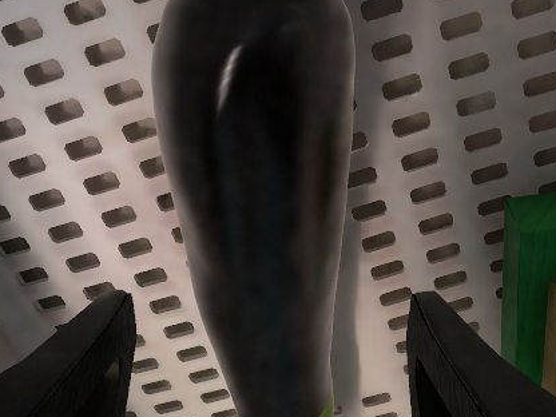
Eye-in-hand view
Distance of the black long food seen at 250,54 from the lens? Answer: About 130 mm.
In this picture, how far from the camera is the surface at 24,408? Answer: About 103 mm.
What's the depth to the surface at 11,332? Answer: About 218 mm.
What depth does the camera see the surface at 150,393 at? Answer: About 239 mm.
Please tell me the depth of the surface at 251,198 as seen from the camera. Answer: About 152 mm.
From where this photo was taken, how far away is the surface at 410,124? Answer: About 195 mm.
